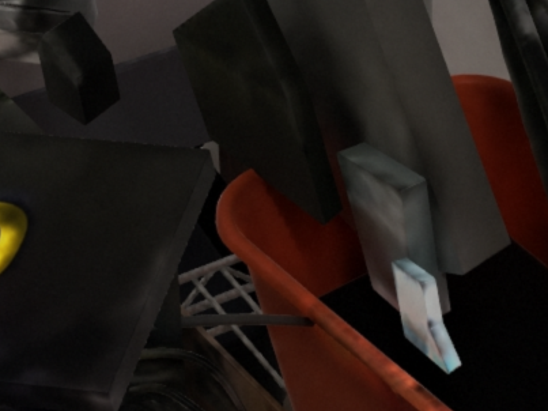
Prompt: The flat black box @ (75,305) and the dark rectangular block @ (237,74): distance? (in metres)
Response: 0.22 m

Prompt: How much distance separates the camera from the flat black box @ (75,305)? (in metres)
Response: 1.97 m

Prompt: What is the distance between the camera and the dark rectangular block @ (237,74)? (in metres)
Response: 2.14 m

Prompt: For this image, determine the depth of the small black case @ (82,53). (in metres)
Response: 2.17 m

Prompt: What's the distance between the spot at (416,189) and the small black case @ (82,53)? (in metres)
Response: 0.23 m

